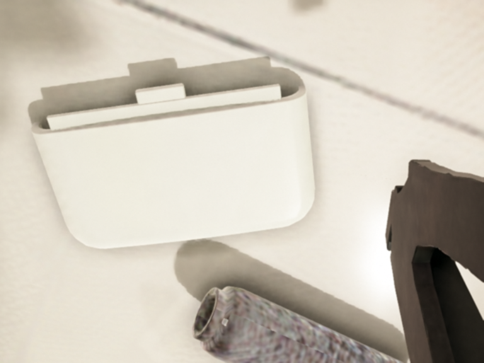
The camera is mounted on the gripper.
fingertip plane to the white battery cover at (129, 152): 27 mm
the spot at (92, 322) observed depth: 142 mm
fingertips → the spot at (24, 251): 59 mm
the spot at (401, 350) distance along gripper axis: 38 mm
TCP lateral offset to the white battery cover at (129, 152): Left by 10 mm
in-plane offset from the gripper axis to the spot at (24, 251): Left by 37 mm; down by 30 mm
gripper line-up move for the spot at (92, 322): Left by 25 mm; down by 52 mm
